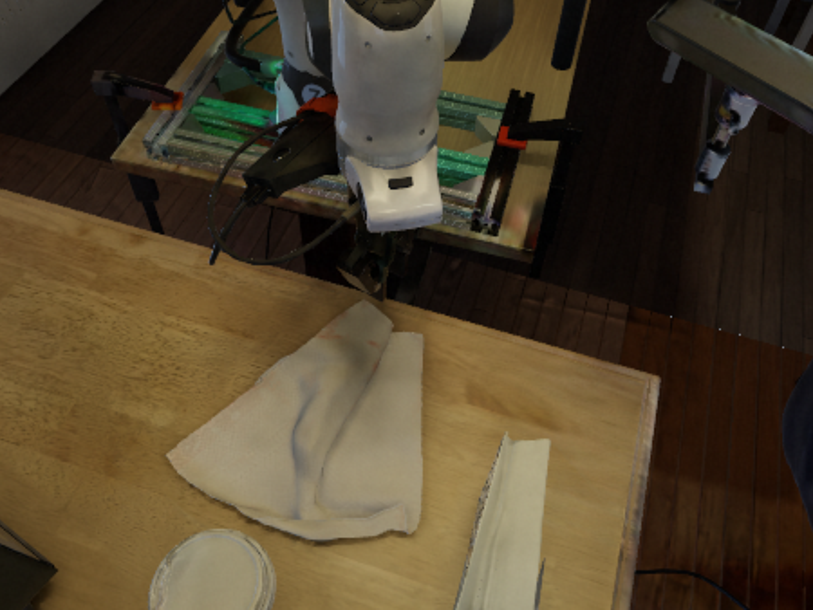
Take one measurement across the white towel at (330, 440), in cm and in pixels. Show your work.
Actual size ≈ 23.4 cm
Endpoints: (270, 368), (408, 534)
Size in pixels = √((408 − 270)² + (534 − 368)²) = 216 px
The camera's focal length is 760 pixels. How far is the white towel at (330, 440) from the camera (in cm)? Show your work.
Distance = focal length × actual size ÷ size in pixels = 760 × 23.4 ÷ 216 = 82.3 cm
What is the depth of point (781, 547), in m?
1.648
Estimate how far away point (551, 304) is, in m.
2.031
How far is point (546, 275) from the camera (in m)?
2.092
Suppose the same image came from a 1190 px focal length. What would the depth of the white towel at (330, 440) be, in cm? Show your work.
Distance = focal length × actual size ÷ size in pixels = 1190 × 23.4 ÷ 216 = 128.9 cm
